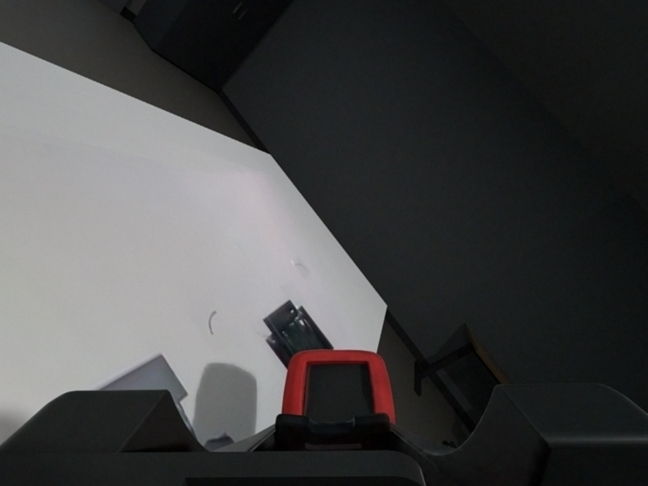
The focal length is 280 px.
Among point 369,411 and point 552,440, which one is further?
point 369,411

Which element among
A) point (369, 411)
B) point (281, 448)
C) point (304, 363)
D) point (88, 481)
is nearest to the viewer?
point (88, 481)

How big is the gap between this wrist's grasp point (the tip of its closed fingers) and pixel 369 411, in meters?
0.060

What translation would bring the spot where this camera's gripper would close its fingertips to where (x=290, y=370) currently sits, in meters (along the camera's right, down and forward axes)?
(-0.029, 0.005, 0.075)

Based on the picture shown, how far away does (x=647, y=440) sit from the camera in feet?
0.122

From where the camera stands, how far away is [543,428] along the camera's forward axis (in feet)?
0.127

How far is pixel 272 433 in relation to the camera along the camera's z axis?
0.112 metres

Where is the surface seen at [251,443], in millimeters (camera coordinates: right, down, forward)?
(-24, 68, 94)

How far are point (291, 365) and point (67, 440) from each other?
0.630 feet

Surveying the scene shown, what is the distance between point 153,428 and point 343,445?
0.093 metres

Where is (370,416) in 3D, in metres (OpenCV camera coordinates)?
(0.018, 0.069, 0.110)

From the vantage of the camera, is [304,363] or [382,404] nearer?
[382,404]

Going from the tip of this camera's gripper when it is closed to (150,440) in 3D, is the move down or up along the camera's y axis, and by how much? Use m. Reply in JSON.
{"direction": "up", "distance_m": 0.062}

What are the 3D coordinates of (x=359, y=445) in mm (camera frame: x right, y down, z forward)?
(15, 82, 113)

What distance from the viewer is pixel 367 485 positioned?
0.109 ft

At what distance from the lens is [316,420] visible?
0.187 meters

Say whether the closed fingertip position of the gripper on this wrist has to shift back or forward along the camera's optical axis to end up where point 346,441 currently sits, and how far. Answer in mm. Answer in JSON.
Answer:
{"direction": "back", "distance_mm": 29}

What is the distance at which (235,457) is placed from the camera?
0.035 metres

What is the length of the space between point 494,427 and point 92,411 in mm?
66

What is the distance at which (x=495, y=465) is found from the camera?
4.8cm

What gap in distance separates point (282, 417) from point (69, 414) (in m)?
0.083

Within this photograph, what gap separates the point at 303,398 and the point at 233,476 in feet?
0.616

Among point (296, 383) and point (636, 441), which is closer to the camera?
point (636, 441)

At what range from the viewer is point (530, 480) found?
0.132 ft

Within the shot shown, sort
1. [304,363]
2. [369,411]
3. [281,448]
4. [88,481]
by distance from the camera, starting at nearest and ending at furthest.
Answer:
1. [88,481]
2. [281,448]
3. [369,411]
4. [304,363]

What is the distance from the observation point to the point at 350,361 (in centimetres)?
21.3

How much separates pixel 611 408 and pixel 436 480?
4.8cm
